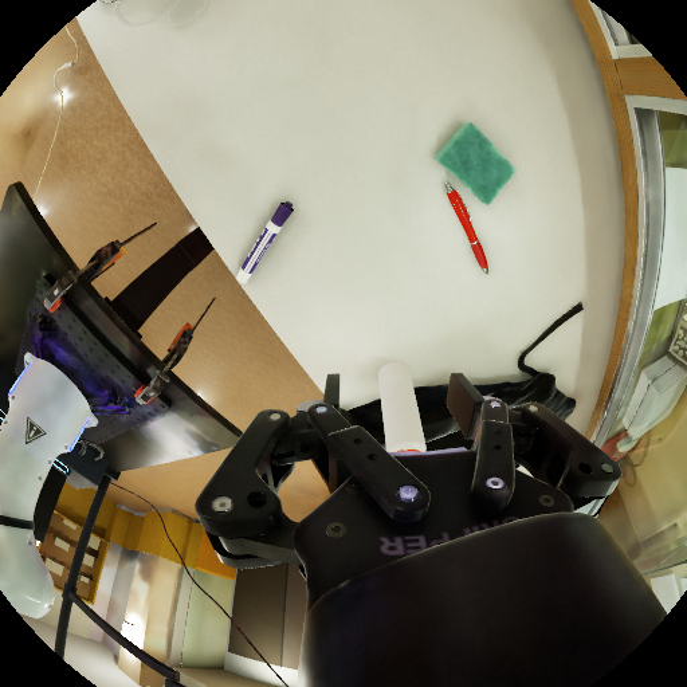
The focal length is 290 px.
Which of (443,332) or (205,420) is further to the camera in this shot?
(205,420)

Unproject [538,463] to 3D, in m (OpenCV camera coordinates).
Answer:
(0.089, 0.055, 0.104)

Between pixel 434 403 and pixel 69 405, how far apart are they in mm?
620

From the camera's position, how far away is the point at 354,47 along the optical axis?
0.627ft

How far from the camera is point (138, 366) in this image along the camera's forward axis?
372mm

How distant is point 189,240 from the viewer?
0.631 metres

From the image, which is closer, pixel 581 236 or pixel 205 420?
pixel 581 236

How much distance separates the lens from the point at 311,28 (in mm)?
175

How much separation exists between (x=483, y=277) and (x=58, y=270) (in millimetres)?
604

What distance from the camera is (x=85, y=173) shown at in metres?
0.798

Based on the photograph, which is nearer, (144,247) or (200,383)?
(144,247)

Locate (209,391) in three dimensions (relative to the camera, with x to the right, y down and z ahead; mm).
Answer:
(-815, 291, 1636)

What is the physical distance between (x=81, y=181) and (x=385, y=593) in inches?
65.77

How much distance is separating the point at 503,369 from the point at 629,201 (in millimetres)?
355

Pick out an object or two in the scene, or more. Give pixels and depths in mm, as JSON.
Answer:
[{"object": "red pen", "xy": [451, 193], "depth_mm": 285}, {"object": "green sponge", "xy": [460, 150], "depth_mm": 248}, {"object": "white squeeze bottle", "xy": [400, 417], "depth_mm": 369}]

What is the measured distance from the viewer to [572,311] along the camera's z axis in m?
0.385

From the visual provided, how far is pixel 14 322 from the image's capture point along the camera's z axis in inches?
12.25

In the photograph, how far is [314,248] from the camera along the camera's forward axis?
0.343 meters
